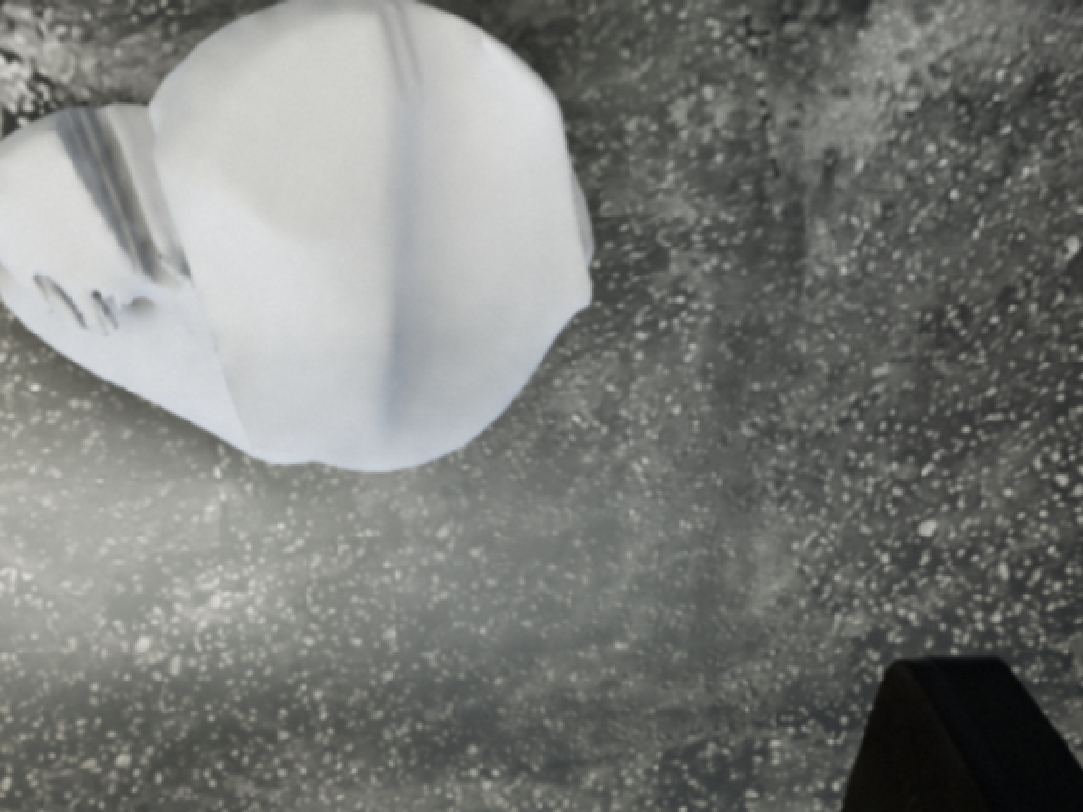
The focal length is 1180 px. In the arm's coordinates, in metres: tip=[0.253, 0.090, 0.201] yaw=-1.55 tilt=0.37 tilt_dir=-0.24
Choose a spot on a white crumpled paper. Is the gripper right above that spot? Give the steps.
White crumpled paper: pixel (445, 248)
Where the gripper would land: (293, 452)
Error right in the image ≈ 0.023 m
Error up in the image ≈ 0.041 m
Image right, in the arm's axes = (cos(yaw), sin(yaw)) = (cos(-1.55), sin(-1.55)) = (0.021, -1.000)
Image up, in the arm's axes = (-sin(yaw), cos(yaw)) = (1.000, 0.021)
Move = error right · image right + error up · image up = 0.023 · (0.021, -1.000) + 0.041 · (1.000, 0.021) = (0.041, -0.022) m
Target = tip + move = (0.253, 0.090) + (0.041, -0.022) = (0.294, 0.068) m
Length of the move = √(0.041² + (-0.022)²) = 0.047 m
Lined up (within 0.02 m)? 0.047 ≥ 0.02, so no
